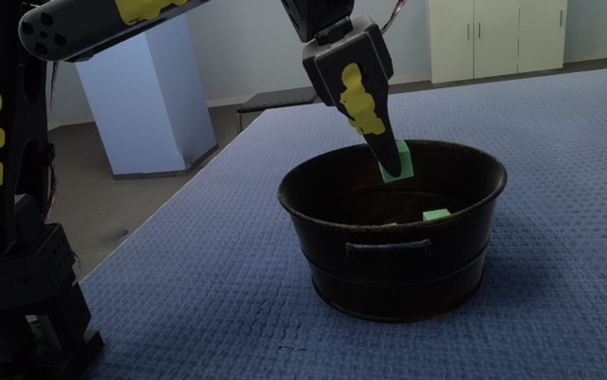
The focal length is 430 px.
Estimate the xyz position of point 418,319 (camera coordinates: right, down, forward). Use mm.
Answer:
(82, 92, 305)

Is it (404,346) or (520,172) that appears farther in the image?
(520,172)

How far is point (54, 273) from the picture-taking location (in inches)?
10.21

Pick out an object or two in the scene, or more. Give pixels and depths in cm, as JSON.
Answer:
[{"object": "dark container", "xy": [433, 253], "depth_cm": 27.8}]

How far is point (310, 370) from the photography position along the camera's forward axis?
0.28 m

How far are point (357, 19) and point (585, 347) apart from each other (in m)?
0.25

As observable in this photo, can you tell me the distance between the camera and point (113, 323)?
1.188ft

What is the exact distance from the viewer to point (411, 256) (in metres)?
0.28

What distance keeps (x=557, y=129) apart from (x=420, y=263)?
0.47m

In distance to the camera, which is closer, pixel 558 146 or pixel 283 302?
pixel 283 302

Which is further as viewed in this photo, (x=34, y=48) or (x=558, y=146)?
(x=558, y=146)

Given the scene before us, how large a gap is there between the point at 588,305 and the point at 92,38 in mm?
345

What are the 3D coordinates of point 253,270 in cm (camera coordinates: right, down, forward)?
(-4.7, 7.5, 40.4)

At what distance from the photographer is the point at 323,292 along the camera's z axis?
0.34m

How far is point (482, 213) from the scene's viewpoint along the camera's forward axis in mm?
282

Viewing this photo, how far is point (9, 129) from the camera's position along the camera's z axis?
8.59 inches

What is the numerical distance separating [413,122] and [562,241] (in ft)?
1.44

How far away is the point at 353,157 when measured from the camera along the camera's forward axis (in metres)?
0.42
